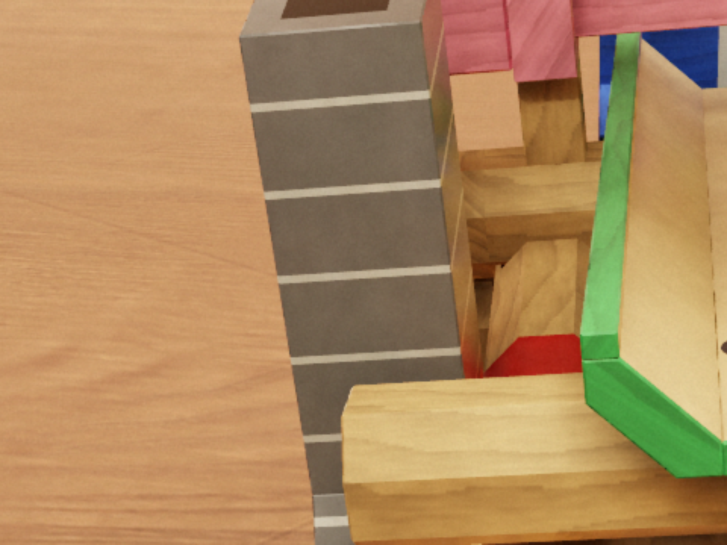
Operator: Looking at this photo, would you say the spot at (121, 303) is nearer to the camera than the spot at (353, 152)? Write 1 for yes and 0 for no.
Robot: 0
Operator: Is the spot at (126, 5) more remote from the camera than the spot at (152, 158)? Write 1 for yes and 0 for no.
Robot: 1
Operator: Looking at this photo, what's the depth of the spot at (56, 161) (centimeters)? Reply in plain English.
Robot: About 65.1 cm from the camera.
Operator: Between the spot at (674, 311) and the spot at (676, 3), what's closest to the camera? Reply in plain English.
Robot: The spot at (674, 311).
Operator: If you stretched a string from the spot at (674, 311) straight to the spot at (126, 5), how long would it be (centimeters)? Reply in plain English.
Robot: It comes to 53.1 cm.
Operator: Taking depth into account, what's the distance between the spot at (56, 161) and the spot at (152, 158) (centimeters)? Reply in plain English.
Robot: Around 3.0 cm.
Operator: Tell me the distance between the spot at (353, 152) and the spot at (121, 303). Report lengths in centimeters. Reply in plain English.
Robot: The distance is about 27.4 cm.
